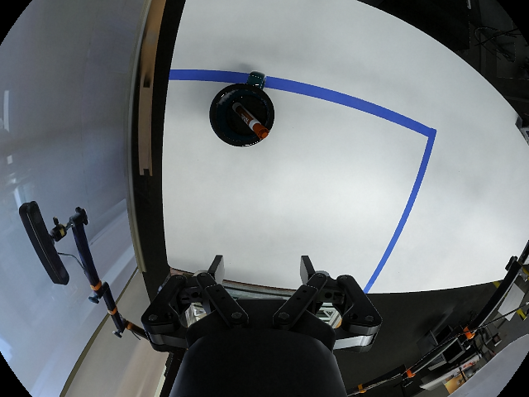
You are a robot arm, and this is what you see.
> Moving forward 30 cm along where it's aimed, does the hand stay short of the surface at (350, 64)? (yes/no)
No.
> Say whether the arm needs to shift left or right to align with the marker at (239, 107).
Left.
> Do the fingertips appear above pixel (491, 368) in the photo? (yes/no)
Yes.
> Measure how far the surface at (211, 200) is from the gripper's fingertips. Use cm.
29.6 cm.
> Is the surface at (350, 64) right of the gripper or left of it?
Right.
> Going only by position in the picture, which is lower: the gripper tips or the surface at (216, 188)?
The gripper tips.
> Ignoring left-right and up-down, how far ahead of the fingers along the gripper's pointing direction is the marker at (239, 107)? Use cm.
18.3 cm.
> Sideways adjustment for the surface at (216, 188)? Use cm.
10.3 cm to the left.
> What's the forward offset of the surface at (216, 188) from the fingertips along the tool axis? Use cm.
26.4 cm.
